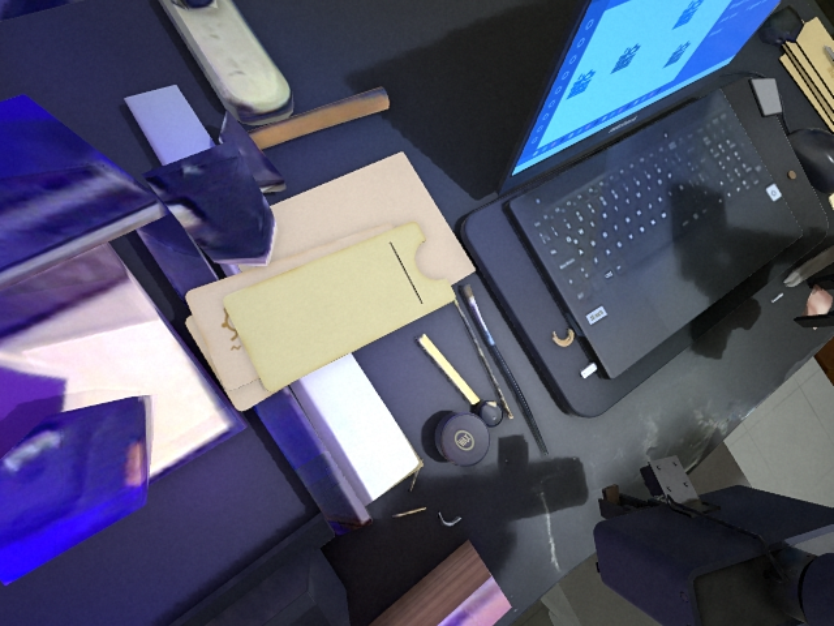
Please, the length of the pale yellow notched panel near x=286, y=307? 187 millimetres
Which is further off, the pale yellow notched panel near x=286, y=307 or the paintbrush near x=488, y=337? the paintbrush
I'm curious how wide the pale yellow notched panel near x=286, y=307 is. 97 millimetres
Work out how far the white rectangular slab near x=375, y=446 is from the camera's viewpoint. 405 millimetres
